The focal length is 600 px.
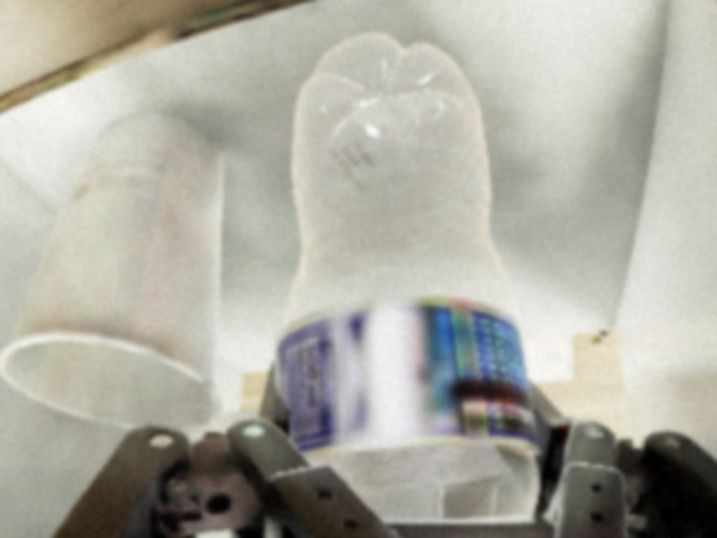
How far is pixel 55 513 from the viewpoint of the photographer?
0.24 metres

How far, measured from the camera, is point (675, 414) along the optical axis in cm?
25.3

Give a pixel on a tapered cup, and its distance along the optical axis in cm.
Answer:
(116, 271), 17.7 cm

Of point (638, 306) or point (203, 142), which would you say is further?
point (638, 306)

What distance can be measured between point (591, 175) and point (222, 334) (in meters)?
0.26

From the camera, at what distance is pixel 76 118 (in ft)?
0.74

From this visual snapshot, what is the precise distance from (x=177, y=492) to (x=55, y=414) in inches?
7.20

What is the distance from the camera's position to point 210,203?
22.6 centimetres

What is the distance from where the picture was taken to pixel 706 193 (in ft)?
0.62

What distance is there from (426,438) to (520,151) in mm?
171

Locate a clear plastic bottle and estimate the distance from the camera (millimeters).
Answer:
(405, 273), 135 millimeters

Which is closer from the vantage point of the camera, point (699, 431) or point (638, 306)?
point (699, 431)

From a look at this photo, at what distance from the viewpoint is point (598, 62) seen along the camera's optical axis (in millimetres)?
208

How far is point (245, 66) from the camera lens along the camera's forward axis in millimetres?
211

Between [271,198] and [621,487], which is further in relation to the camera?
[271,198]

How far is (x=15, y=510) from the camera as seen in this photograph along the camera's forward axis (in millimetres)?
213

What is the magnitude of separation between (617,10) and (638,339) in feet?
0.68

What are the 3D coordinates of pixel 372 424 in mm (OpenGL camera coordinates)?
(3, -31, -118)

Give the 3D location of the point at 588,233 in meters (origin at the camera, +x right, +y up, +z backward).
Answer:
(0.123, 0.020, -0.304)
